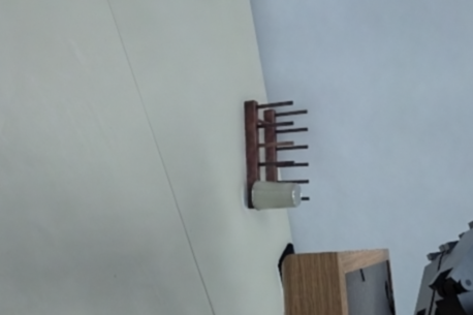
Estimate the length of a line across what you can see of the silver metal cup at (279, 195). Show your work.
Physical span ≈ 9.5 cm
Opposite edges: (251, 195), (301, 195)
Apparent span = 301 − 251 = 50 px
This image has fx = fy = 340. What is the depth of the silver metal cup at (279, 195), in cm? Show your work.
Depth = focal length × physical span ÷ apparent span = 340 × 9.5 ÷ 50 = 64.6 cm
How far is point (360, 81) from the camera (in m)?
0.709
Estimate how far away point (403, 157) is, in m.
0.752
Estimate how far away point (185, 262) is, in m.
0.498
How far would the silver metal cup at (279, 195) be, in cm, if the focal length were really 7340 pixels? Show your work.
Depth = focal length × physical span ÷ apparent span = 7340 × 9.5 ÷ 50 = 1394.6 cm
